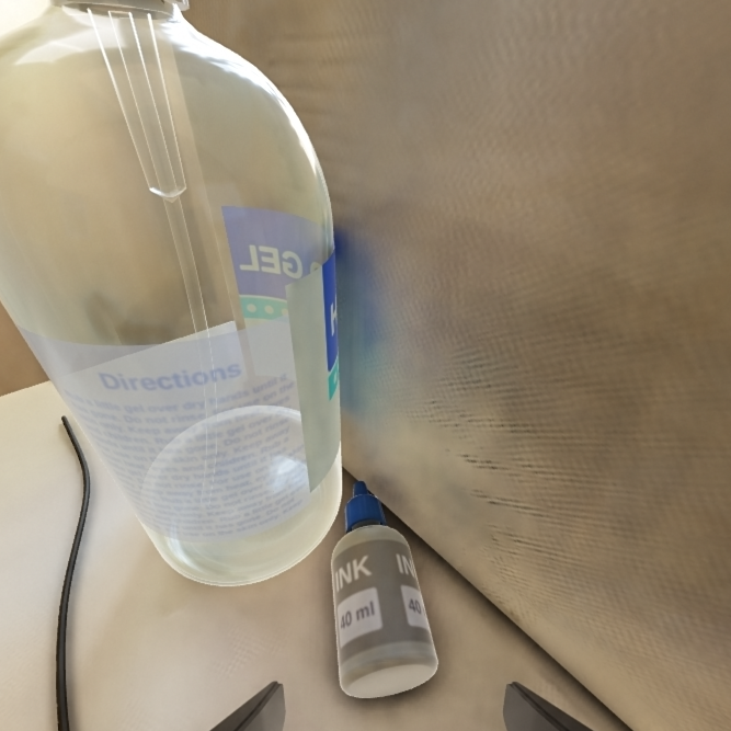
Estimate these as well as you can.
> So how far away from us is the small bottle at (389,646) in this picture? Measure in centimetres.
It's about 12.3 cm away.
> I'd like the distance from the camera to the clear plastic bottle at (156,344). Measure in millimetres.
Its depth is about 92 mm.
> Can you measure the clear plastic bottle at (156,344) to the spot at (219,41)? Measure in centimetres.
Roughly 13.2 cm.
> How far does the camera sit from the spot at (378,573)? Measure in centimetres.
Close to 14.3 cm.
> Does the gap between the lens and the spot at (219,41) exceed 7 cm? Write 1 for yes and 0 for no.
1
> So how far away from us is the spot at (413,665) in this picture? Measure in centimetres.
12.3 cm.
